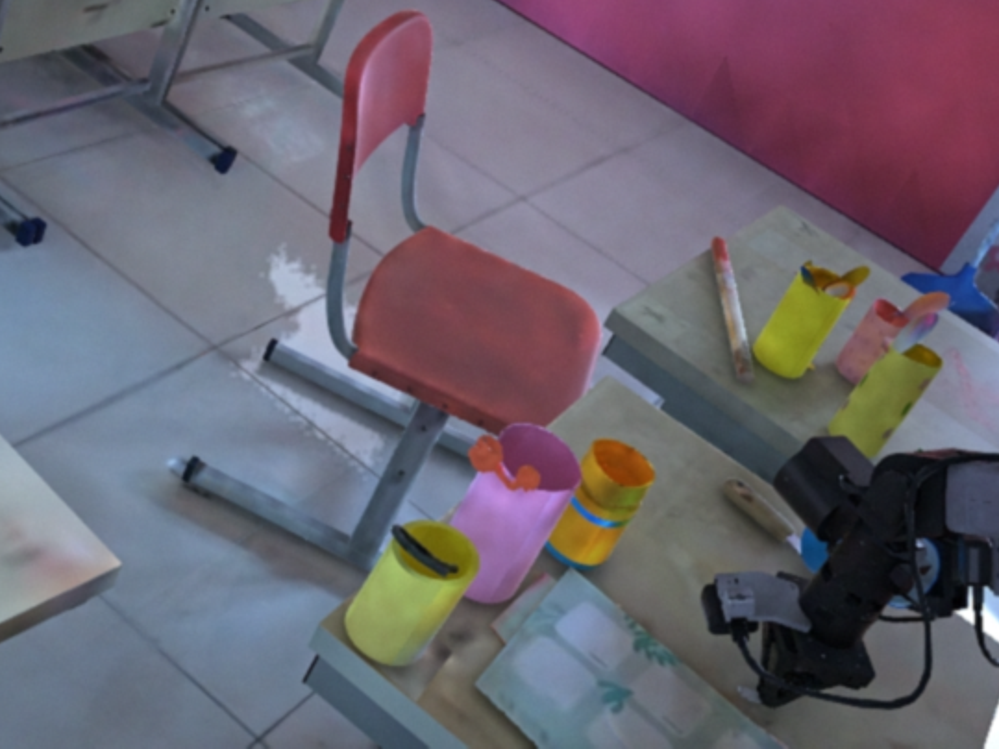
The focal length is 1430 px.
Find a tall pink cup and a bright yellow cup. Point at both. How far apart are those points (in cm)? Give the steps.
Tall pink cup: pixel (507, 513), depth ≈ 118.1 cm
Bright yellow cup: pixel (787, 344), depth ≈ 173.3 cm
Gap in the image plane ≈ 43.3 cm
Depth gap = 173.3 - 118.1 = 55.2 cm
Distance = √(gap in the image plane² + depth gap²) = √(43.3² + 55.2²) = 70.2 cm
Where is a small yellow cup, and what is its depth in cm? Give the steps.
Pixel: (409, 559)
Edges: (376, 659), (448, 525)
Size in pixels = √((448 - 376)² + (659 - 525)²) = 152 px
Actual size ≈ 12.1 cm
Distance from the camera = focal length × actual size / size in pixels = 1430 × 12.1 / 152 = 113.8 cm
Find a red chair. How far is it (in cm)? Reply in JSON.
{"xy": [437, 291], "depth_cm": 225.2}
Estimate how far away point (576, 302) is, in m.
2.36
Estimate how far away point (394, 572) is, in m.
1.09
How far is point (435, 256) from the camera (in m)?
2.33
